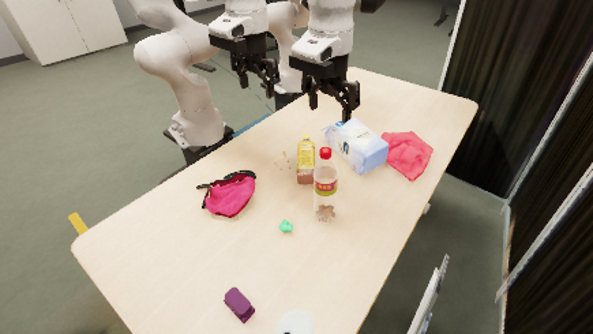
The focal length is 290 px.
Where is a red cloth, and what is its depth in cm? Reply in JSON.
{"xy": [412, 158], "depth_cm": 96.3}
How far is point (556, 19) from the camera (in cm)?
104.0
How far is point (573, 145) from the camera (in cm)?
92.7
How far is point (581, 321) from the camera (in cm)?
60.7
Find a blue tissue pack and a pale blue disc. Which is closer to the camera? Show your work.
Blue tissue pack: pixel (351, 145), depth ≈ 95.5 cm
Pale blue disc: pixel (300, 326), depth ≈ 58.4 cm
Compare the depths: 58.4 < 95.5
Closer to the camera: pale blue disc
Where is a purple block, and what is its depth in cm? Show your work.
Location: (247, 311)
Endpoints: (227, 291), (250, 317)
Size in pixels = sqrt((250 - 227)^2 + (317 - 291)^2) = 35 px
Real size ≈ 7.0 cm
Depth = focal length * real size / size in pixels = 290 * 7.0 / 35 = 58.0 cm
